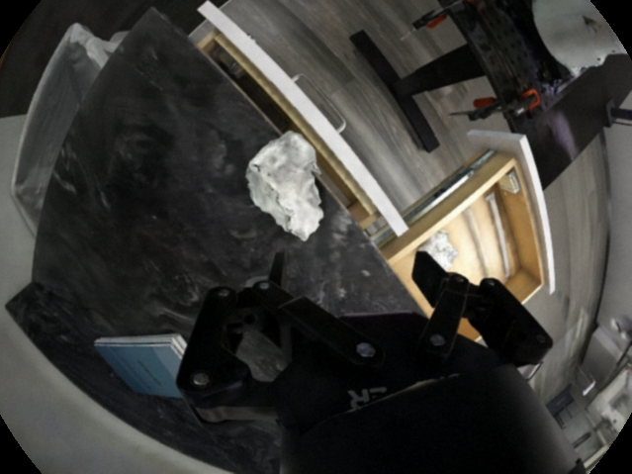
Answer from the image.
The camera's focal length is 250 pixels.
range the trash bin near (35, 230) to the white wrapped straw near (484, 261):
108.6 cm.
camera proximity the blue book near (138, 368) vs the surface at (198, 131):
The surface at (198, 131).
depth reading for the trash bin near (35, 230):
34.1 cm.
